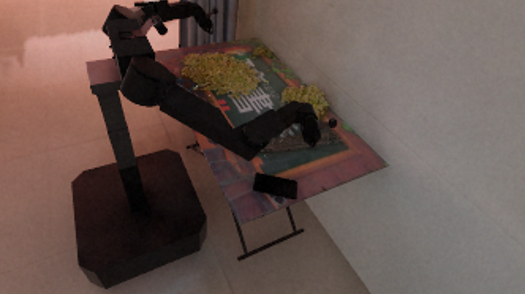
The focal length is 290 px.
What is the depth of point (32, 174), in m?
1.90
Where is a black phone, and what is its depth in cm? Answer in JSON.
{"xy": [266, 184], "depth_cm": 109.3}
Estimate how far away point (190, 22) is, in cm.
192.1
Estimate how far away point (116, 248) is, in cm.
136.3
